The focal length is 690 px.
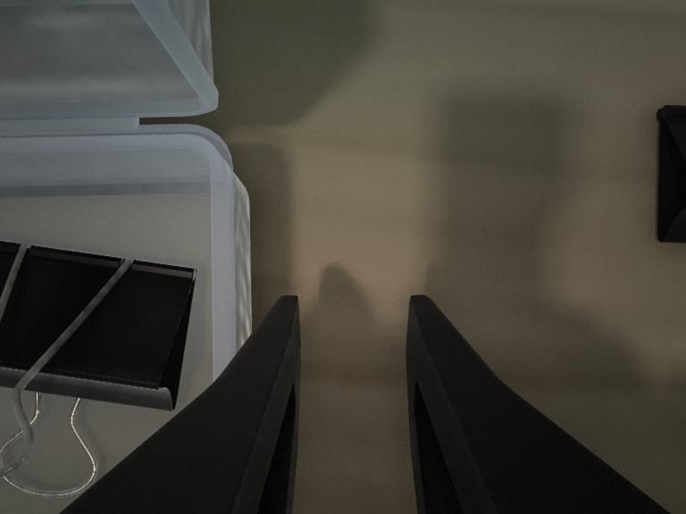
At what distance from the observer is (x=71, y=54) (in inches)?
4.26

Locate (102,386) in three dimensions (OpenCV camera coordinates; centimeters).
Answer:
(-4.8, 2.6, 13.8)

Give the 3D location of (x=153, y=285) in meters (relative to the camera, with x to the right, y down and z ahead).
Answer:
(-0.039, 0.006, 0.142)

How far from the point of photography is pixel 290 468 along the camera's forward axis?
106mm

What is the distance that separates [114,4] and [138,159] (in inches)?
1.20

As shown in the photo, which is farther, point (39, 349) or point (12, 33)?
point (39, 349)

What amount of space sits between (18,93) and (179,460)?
0.070 m

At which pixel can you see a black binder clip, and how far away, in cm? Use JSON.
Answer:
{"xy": [135, 334], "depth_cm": 13.4}

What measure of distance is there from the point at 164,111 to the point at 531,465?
0.074 metres

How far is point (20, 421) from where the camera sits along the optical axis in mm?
112

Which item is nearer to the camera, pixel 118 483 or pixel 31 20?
pixel 118 483

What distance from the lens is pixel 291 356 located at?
10.1cm

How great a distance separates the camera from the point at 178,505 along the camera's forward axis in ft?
0.200

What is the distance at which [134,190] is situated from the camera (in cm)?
15.1

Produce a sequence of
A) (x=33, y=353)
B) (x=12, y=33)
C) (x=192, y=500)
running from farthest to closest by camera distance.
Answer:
(x=33, y=353) → (x=12, y=33) → (x=192, y=500)

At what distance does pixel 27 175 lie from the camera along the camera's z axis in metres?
0.142

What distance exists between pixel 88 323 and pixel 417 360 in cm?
6.8

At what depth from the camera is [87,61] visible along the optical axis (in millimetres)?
108
